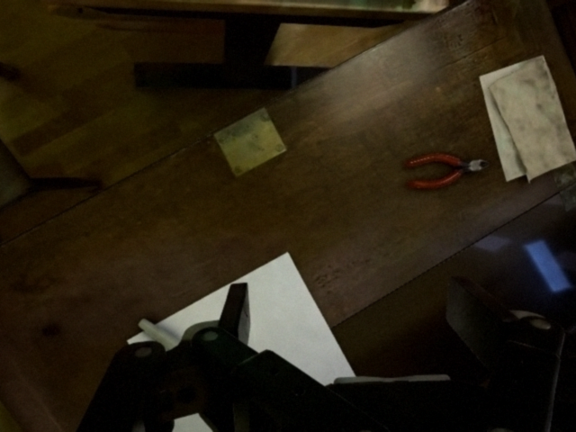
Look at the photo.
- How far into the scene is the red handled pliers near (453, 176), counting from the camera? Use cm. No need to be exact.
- about 55 centimeters
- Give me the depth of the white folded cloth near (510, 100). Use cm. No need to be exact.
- about 55 centimeters
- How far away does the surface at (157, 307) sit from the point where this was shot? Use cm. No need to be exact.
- about 51 centimeters
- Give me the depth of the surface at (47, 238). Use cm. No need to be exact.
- about 48 centimeters
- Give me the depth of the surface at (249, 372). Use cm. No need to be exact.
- about 9 centimeters
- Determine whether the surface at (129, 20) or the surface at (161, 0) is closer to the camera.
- the surface at (161, 0)
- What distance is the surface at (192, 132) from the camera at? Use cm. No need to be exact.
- about 125 centimeters
